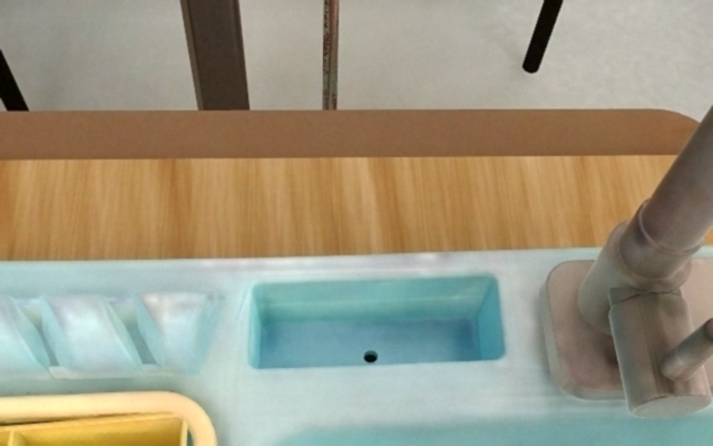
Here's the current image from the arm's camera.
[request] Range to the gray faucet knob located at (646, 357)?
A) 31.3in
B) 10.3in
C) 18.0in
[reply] B
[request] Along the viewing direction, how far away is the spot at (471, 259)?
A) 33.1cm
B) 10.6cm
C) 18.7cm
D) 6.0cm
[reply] A
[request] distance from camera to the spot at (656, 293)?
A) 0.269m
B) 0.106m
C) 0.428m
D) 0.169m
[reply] A
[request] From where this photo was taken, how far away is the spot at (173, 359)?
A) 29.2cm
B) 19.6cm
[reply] A
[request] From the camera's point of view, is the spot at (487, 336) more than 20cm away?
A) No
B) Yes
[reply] B
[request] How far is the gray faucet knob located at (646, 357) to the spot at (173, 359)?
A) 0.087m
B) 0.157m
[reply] B
